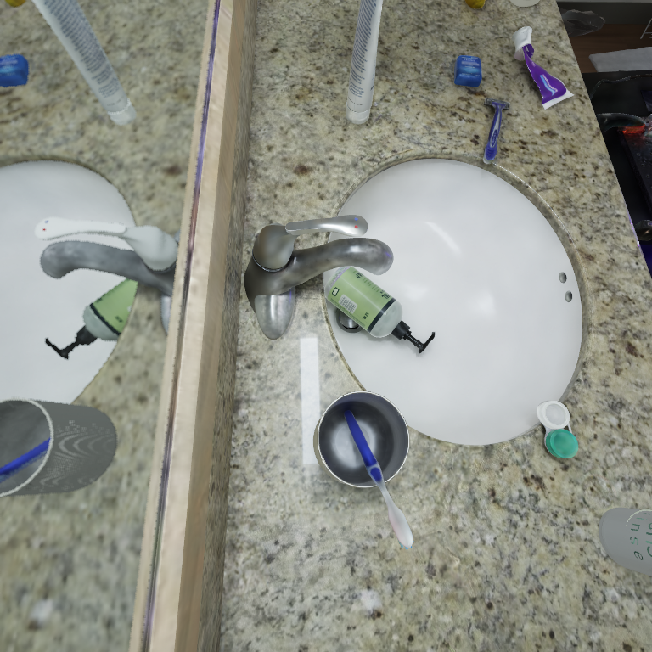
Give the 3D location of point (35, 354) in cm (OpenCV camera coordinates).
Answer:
(-11.5, 1.1, 14.7)

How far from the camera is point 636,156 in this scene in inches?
27.43

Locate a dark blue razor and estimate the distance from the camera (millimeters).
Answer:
[489,152], 543 millimeters

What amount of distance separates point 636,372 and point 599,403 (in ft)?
0.22

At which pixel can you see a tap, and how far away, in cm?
(272,298), 45.0 cm

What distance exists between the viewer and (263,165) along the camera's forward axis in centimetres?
54.3

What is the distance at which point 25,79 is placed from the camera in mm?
145

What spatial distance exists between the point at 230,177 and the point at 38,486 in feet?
1.19

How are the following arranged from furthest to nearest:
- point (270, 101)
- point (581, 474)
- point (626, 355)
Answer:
point (270, 101) → point (626, 355) → point (581, 474)

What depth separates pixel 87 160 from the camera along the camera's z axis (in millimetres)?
183

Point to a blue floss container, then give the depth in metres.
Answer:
(463, 75), 0.588 metres

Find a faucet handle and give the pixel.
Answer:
[277, 246]

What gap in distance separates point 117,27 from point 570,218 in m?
0.56

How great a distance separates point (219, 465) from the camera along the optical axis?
1.193ft

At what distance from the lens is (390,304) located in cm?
56.4

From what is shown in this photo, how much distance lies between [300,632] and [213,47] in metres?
0.62

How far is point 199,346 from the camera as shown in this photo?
31.0 centimetres

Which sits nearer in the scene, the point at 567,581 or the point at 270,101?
the point at 567,581

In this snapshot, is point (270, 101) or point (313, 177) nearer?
point (313, 177)

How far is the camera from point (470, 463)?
16.30 inches

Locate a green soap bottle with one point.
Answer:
(349, 289)

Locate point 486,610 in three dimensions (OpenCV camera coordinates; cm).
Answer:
(16.0, 28.3, 36.9)
